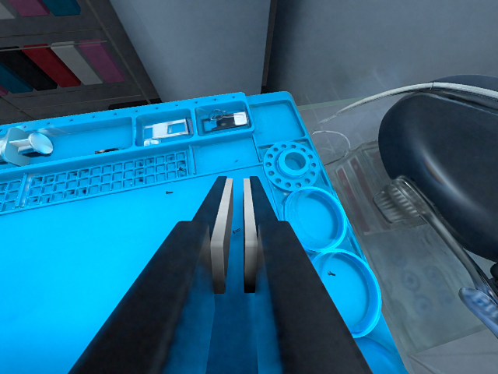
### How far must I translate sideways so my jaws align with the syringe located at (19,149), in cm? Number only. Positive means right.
-14.6

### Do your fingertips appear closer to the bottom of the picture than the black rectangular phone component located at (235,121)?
Yep

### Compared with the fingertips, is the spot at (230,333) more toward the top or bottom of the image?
Bottom

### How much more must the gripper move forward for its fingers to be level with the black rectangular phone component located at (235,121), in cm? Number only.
6.5

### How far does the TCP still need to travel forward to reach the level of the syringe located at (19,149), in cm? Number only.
4.0

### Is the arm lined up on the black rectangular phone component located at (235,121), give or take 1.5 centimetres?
Nope

